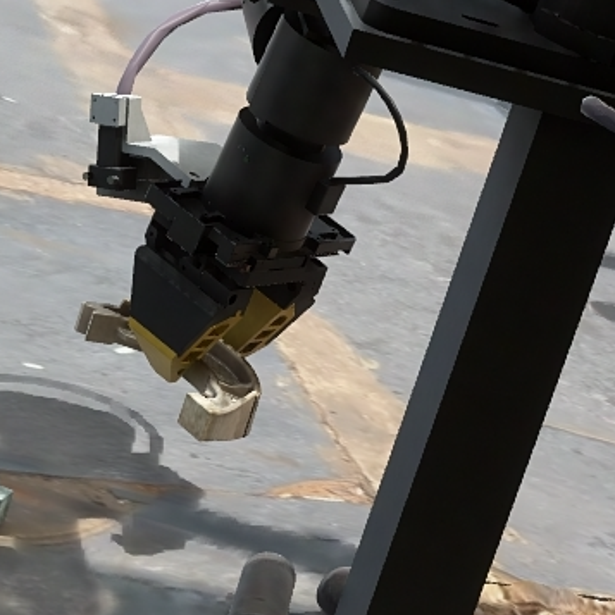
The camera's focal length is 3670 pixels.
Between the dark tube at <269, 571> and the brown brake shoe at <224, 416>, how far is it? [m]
About 0.08 m apart.
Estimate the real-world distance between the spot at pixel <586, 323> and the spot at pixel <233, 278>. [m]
My estimate is 0.61 m.
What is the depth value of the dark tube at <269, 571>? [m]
Estimated at 1.80 m.
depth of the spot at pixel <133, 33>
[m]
Depth: 2.70 m.
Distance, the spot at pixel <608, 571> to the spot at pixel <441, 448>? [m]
Just about 0.60 m.
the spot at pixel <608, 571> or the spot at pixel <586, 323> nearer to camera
The spot at pixel <608, 571> is the nearer one.
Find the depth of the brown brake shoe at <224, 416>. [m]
1.81 m, roughly.
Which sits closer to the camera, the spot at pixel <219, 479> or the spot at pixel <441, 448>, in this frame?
The spot at pixel <441, 448>, it seems.
